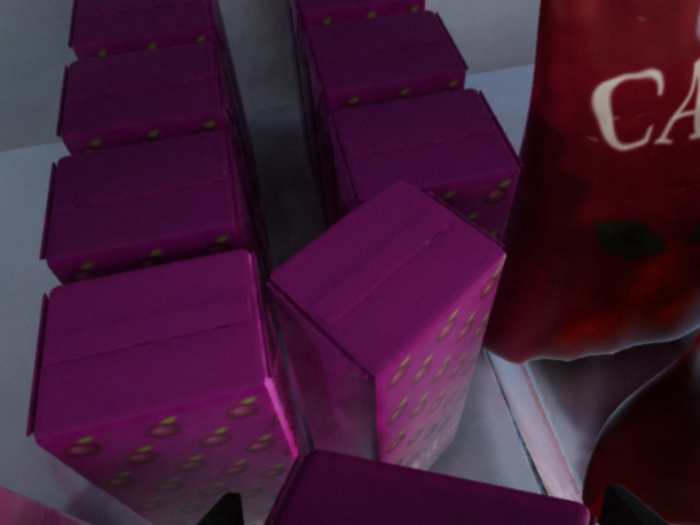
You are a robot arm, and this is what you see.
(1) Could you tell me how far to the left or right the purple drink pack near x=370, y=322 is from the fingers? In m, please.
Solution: 0.011 m left.
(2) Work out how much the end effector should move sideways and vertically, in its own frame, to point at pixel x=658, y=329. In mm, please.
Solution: 110 mm right, 33 mm down.
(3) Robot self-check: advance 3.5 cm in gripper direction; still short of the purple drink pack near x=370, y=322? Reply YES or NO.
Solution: NO.
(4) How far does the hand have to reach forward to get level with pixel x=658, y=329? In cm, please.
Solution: Roughly 12.3 cm.
